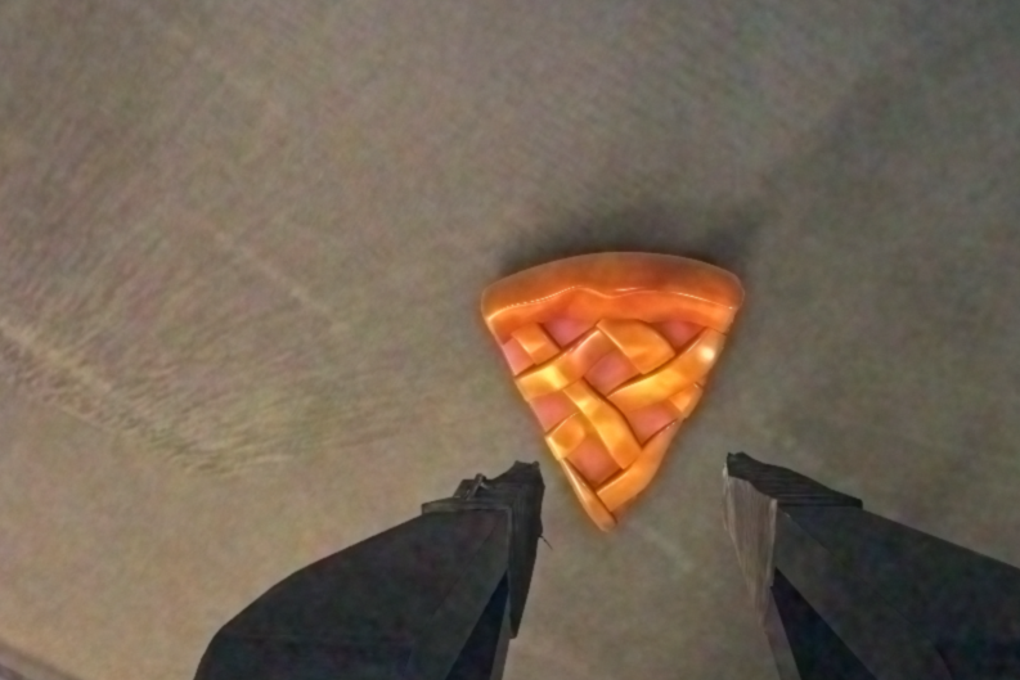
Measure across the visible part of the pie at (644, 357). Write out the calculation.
Actual span ≈ 5.3 cm
Edges: (535, 416), (739, 307)
Apparent span = √((739 - 535)² + (416 - 307)²) = 231 px
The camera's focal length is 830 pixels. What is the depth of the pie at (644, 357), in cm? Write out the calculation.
Distance = focal length × actual span / apparent span = 830 × 5.3 / 231 = 19.0 cm
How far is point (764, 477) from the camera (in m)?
0.131
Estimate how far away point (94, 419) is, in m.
0.216
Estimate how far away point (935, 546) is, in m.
0.099
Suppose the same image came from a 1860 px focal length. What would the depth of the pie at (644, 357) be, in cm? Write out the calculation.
Distance = focal length × actual span / apparent span = 1860 × 5.3 / 231 = 42.7 cm
